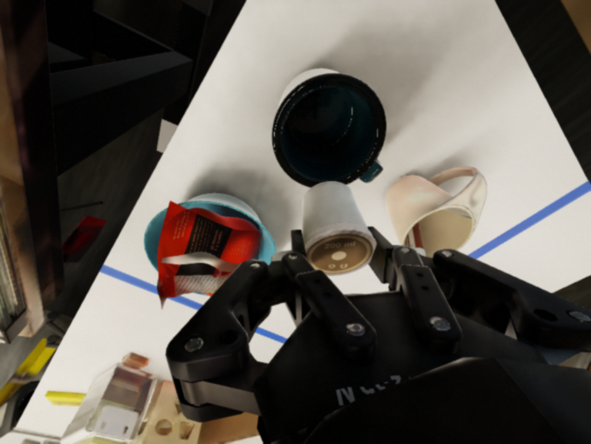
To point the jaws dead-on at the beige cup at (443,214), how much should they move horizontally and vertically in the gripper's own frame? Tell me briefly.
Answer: Shift 7.1 inches right and 1.3 inches down.
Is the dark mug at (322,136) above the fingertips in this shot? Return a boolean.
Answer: True.
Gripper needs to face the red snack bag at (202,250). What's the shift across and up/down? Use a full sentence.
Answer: Aiming the tool tip at the red snack bag at (202,250) without moving forward requires 5.1 inches left and 2.5 inches down.
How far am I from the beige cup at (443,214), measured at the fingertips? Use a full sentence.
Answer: From the fingertips, the distance to the beige cup at (443,214) comes to 9.2 inches.
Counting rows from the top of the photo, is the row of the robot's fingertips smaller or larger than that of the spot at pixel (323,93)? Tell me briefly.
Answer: The row number is larger for the robot's fingertips.
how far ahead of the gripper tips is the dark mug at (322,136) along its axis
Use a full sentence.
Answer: Projected onto the approach axis, the distance from the fingertips to the dark mug at (322,136) comes to 6.3 inches.
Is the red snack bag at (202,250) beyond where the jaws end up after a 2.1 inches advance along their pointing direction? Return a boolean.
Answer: true
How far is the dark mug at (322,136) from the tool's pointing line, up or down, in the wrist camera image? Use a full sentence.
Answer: Measured in the wrist cam image, the dark mug at (322,136)'s vertical distance from the end effector's aim line is 2.5 inches up.
